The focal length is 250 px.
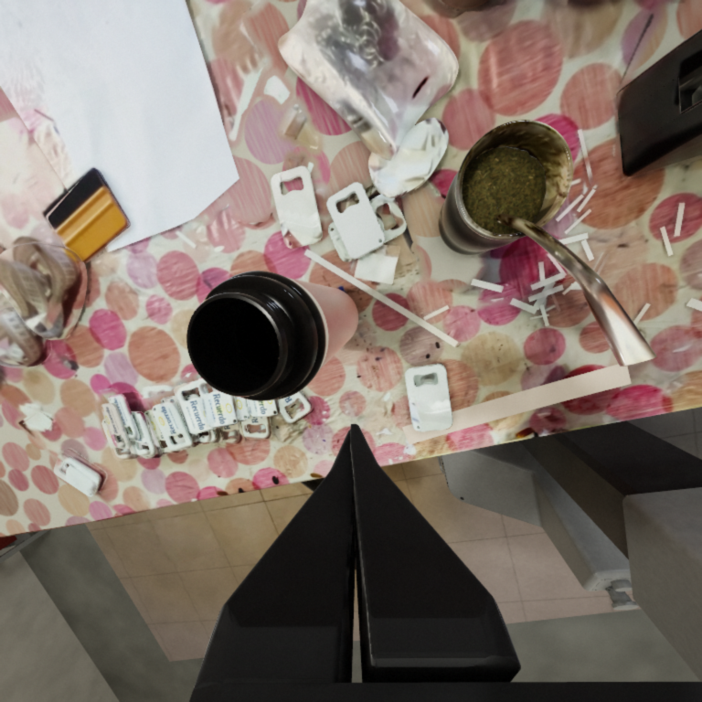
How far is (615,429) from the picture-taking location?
41.8cm

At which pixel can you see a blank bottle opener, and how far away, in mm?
(366, 235), 287 mm

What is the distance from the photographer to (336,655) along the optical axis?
3.4cm

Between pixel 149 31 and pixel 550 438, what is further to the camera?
pixel 550 438

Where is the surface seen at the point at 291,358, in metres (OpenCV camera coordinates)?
(-0.030, 0.004, 0.125)

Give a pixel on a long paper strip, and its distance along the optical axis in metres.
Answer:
[467, 417], 0.322 metres

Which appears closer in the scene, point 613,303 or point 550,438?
point 613,303

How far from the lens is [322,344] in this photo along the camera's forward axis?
14.2 centimetres

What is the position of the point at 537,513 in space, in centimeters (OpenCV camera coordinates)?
(48.1, 41.7, 64.8)

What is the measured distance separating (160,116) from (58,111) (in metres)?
0.15

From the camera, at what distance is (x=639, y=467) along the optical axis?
0.34 meters

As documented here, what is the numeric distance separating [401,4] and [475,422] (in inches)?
17.46

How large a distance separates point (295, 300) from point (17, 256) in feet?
1.56

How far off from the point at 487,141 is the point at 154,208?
0.38m

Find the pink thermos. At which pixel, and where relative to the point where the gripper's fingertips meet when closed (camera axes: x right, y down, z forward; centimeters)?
(254, 329), offset (-7.9, -5.6, 9.0)

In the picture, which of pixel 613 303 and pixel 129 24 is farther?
pixel 129 24

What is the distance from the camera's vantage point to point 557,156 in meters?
0.18

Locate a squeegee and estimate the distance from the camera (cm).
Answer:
(98, 208), 32.9 cm

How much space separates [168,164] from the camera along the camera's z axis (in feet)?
1.02

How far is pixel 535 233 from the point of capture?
6.67 inches

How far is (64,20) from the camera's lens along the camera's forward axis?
0.973 ft
